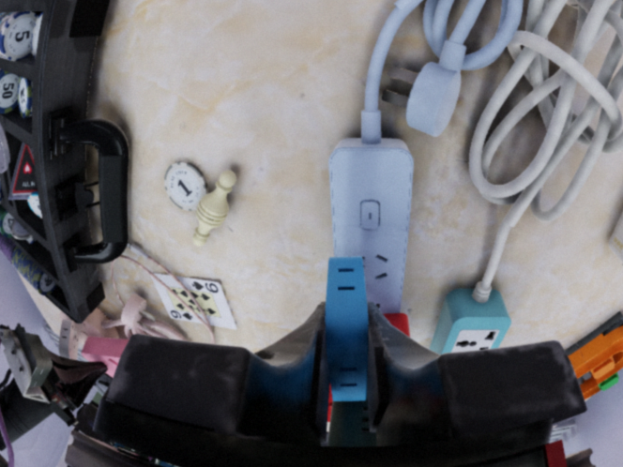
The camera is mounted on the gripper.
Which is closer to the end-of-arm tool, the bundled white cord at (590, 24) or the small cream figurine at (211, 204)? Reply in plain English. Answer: I'd say the small cream figurine.
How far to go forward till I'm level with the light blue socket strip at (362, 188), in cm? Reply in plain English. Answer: About 4.8 centimeters.
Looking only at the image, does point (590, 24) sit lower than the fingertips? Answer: No.
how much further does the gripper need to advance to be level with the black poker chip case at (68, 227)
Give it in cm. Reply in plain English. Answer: The black poker chip case at (68, 227) is 5.3 centimeters ahead.
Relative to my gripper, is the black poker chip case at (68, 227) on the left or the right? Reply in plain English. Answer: For the black poker chip case at (68, 227), it's left.
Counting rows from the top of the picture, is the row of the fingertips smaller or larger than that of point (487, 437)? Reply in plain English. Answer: The row number is smaller for the fingertips.
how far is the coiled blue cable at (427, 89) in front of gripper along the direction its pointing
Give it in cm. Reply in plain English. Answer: 5.0 centimeters forward.
